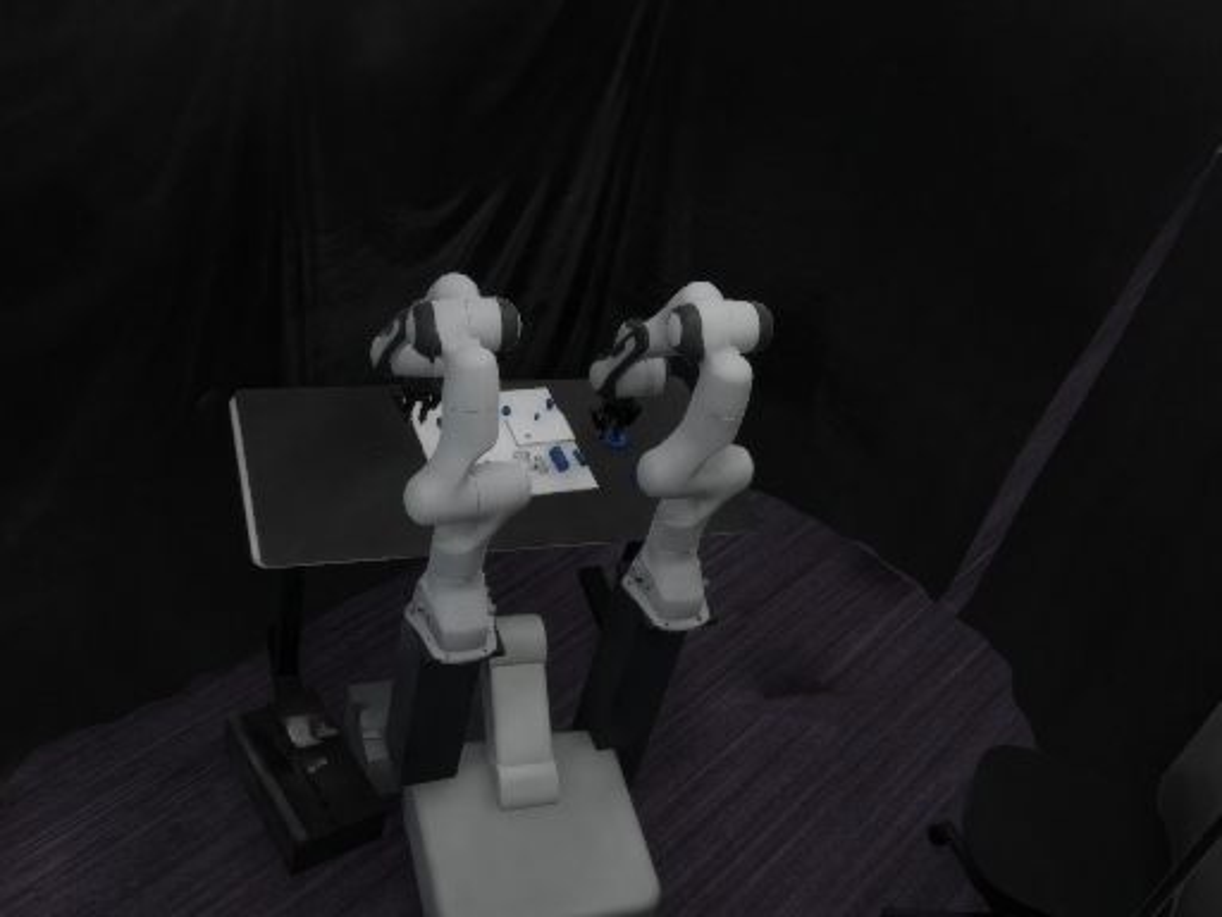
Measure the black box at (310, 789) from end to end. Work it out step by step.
True size ≈ 42.3 cm
Edges: (265, 704), (344, 854)
Size in the image = √((344 - 265)² + (854 - 704)²) = 170 px
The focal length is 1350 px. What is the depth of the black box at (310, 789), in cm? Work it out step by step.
Depth = focal length × true size / size in the image = 1350 × 42.3 / 170 = 335.9 cm
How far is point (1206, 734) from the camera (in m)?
3.026
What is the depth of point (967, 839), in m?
3.042
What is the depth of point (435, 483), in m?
2.574
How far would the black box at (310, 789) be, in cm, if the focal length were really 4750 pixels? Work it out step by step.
Depth = focal length × true size / size in the image = 4750 × 42.3 / 170 = 1181.9 cm
